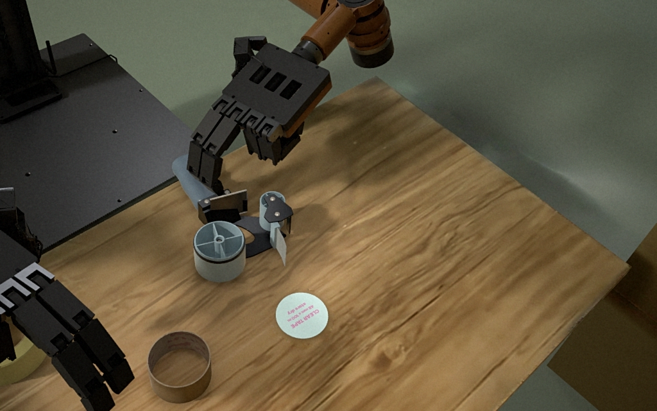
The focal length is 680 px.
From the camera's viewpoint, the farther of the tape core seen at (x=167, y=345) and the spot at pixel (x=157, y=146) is the spot at pixel (x=157, y=146).
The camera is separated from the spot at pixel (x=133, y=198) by 1.556 m.
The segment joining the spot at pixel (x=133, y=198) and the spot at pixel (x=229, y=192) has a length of 0.570 m.
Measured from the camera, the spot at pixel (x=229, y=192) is 1.066 m away.
